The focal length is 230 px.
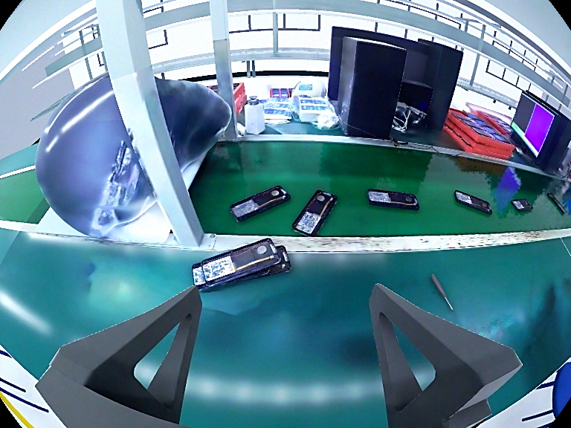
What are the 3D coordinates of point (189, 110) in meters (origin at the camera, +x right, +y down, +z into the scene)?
(-0.199, -0.215, 0.426)

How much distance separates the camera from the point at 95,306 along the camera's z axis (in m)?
0.333

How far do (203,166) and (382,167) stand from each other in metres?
0.532

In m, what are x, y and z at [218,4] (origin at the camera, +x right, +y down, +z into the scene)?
(-0.180, -0.560, 0.430)

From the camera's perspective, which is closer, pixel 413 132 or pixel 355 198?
pixel 355 198

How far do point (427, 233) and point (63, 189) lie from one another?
742 millimetres

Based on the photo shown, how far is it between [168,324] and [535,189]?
130.5 cm

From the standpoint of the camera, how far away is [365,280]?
394 millimetres

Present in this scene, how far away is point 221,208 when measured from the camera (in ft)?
1.732

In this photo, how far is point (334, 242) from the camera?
0.454m

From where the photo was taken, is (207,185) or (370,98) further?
(370,98)

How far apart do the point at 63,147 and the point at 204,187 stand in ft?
1.215

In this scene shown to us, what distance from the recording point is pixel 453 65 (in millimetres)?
641

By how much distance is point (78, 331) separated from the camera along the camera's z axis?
29.0 centimetres

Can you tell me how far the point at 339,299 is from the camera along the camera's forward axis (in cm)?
37.1

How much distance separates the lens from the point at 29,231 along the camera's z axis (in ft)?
1.488
